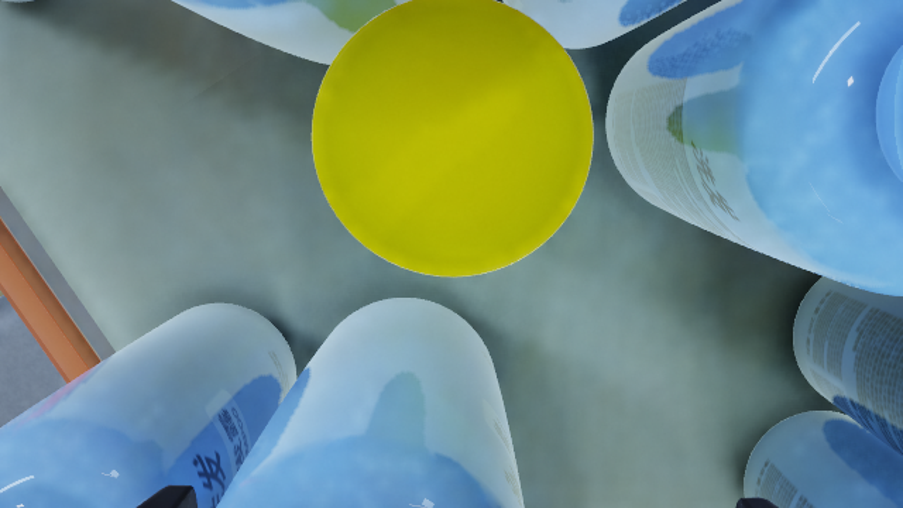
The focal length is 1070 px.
What's the left-right separation from the fingertips to pixel (278, 260)?
61 mm to the left
How far vertically does pixel (352, 23) sit from the gripper's forward line, in the gripper's own frame?
19 mm up
How far left or right should I steer the arm to line up with pixel (352, 23)?
24 mm to the left
How far forward until the jaws are level with pixel (316, 325)?
209 mm
how far left-right is pixel (316, 325) relative to the hand
49 mm to the left
how far in front of the tool tip is pixel (352, 23), along the approach
129 mm
